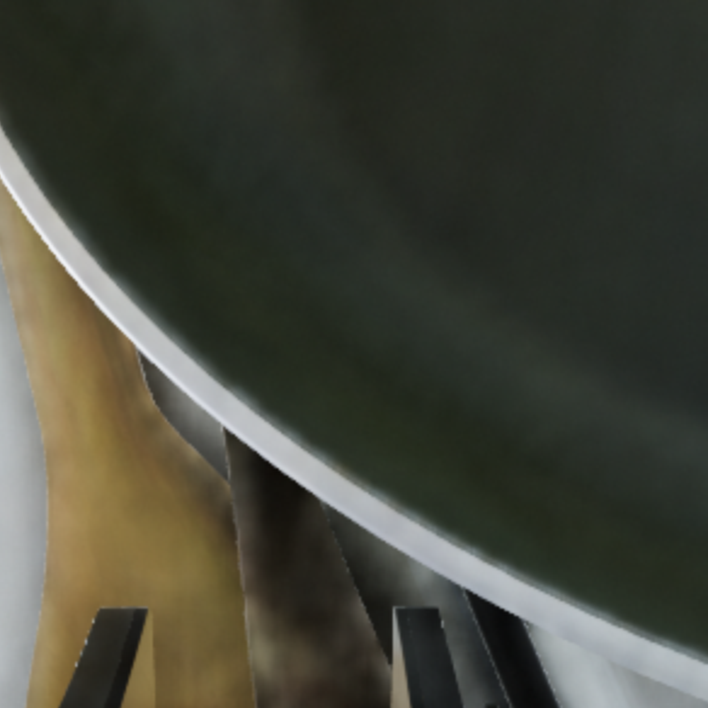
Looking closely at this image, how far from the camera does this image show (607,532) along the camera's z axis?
123 mm

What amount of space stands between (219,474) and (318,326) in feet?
0.206

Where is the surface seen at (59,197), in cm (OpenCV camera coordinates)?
(-2.9, -1.6, 11.6)

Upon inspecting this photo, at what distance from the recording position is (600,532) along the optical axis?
0.123 m

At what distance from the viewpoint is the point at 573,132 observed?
163 millimetres

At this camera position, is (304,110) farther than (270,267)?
Yes

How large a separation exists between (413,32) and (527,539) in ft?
0.289

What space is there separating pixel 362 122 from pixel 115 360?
0.061m

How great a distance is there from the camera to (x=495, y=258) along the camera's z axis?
0.154m

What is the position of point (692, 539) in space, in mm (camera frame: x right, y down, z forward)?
(35, 19, 126)

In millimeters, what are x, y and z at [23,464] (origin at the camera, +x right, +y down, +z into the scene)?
(-56, 19, 199)

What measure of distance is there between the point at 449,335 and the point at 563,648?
0.074 meters

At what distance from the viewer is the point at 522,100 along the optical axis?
0.545 ft

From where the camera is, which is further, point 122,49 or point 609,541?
point 122,49

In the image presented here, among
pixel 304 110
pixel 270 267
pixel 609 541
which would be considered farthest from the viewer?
pixel 304 110

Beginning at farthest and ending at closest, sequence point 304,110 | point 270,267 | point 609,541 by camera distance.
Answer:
point 304,110
point 270,267
point 609,541

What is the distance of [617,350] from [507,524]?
0.128 ft

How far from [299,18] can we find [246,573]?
0.083 m

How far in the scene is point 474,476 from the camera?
0.408 feet

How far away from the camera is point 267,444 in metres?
0.098

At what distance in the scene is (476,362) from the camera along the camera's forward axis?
0.472 feet

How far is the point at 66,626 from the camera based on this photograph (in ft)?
0.600
